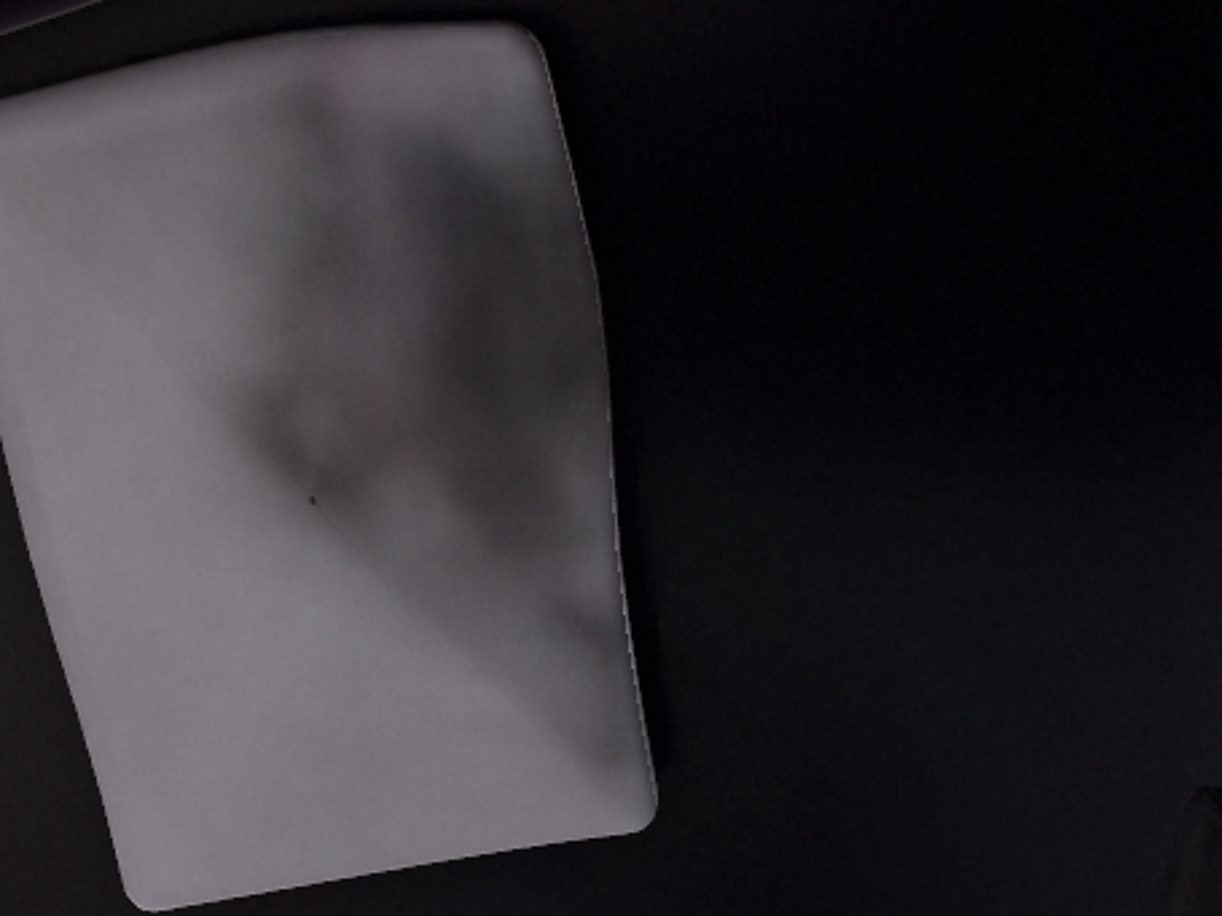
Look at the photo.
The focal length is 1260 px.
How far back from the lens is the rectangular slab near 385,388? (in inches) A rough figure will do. 8 in, roughly.
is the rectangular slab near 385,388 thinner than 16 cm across yes
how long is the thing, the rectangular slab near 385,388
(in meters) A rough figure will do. 0.14 m end to end.
